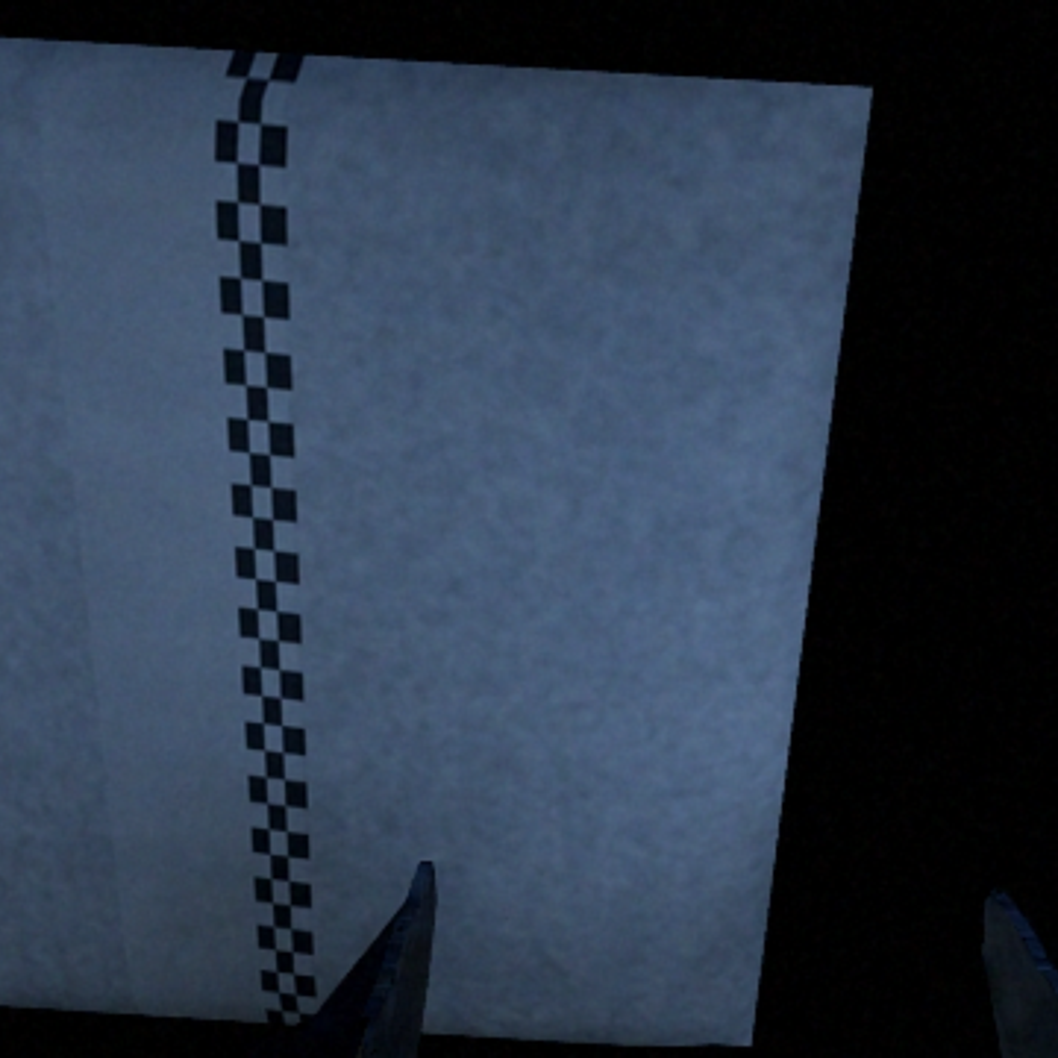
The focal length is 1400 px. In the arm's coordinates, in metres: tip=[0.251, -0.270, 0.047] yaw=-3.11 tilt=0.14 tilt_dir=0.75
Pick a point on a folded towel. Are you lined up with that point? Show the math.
Folded towel: pixel (345, 374)
Spot straight below the gripper: (717, 734)
Gap right in the picture ≈ -0.044 m
Gap up in the picture ≈ 0.047 m
Picture right, in the arm's axes = (cos(yaw), sin(yaw)) = (cos(-3.11), sin(-3.11)) = (-1.000, -0.032)
Picture up, in the arm's axes = (-sin(yaw), cos(yaw)) = (0.032, -1.000)
Move = gap right · picture right + gap up · picture up = -0.044 · (-1.000, -0.032) + 0.047 · (0.032, -1.000) = (0.046, -0.046) m
Target = tip + move = (0.251, -0.270) + (0.046, -0.046) = (0.297, -0.316) m
Length of the move = √(0.046² + (-0.046)²) = 0.065 m
Lined up (within 0.02 m)? 0.065 ≥ 0.02, so no
